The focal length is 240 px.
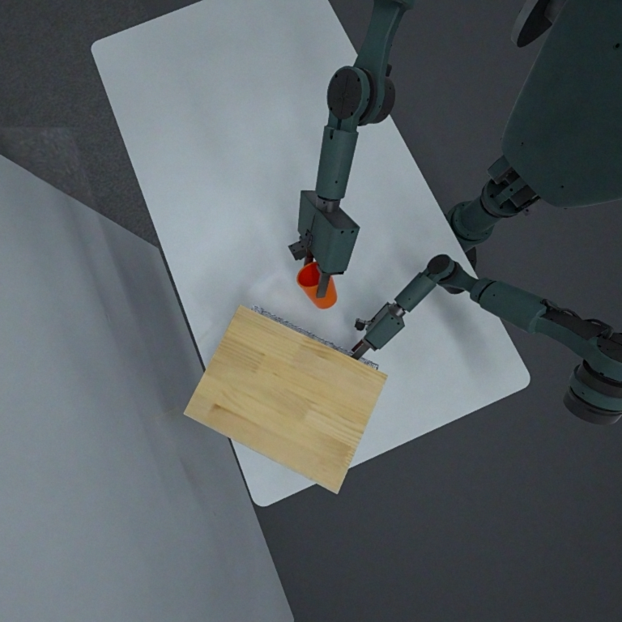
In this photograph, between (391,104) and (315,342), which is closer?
(391,104)

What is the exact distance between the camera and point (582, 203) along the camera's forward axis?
0.474m

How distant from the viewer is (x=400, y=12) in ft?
0.863

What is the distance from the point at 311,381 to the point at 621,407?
18.07 inches

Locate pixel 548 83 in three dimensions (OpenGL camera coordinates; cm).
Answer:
(38.0, 36.4, -39.1)

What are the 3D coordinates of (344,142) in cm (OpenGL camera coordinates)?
(4.3, 21.6, -31.4)

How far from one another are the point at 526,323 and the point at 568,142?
0.322 m

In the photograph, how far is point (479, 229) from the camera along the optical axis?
0.786m

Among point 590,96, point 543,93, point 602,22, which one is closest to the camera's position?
point 602,22

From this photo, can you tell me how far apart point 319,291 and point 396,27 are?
342mm

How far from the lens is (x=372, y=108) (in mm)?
311

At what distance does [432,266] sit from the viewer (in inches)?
20.94

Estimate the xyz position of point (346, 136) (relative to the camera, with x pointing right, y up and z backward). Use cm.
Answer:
(4.5, 22.1, -31.0)

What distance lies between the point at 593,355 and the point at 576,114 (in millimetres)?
373

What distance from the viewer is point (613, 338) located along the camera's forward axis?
1.042 ft

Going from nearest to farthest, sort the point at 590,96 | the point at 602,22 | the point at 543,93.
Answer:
the point at 602,22 < the point at 590,96 < the point at 543,93

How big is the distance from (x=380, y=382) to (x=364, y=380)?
3.5 centimetres

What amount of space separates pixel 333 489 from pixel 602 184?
2.421 feet

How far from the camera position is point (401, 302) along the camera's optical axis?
54.3 cm

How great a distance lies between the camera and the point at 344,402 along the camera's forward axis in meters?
0.519

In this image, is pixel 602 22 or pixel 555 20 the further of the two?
pixel 555 20

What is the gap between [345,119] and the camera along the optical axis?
307 millimetres

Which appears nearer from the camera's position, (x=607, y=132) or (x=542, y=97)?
(x=607, y=132)
